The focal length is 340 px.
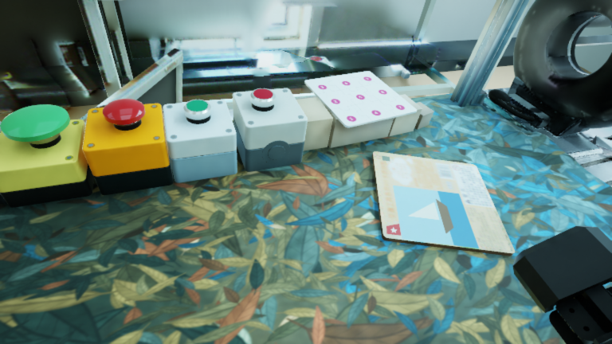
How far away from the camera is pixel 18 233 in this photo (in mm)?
325

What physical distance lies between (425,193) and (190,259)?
281 millimetres

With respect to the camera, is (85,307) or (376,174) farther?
(376,174)

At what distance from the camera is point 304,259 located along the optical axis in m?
0.340

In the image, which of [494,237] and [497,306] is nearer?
[497,306]

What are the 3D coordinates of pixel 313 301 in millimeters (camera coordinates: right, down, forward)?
(7, 117, 309)

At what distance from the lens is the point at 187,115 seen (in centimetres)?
37.3

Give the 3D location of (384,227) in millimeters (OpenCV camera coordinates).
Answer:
(86, 61, 376)

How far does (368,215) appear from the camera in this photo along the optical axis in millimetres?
393

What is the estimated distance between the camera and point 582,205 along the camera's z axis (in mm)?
449

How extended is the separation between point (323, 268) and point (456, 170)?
0.805ft

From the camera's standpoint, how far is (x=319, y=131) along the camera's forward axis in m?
0.449

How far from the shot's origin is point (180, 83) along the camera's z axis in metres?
0.882

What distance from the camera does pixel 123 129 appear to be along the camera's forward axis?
0.353 m

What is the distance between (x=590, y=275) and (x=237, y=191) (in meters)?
0.317

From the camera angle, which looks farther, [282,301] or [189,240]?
[189,240]

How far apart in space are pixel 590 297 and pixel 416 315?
0.439ft
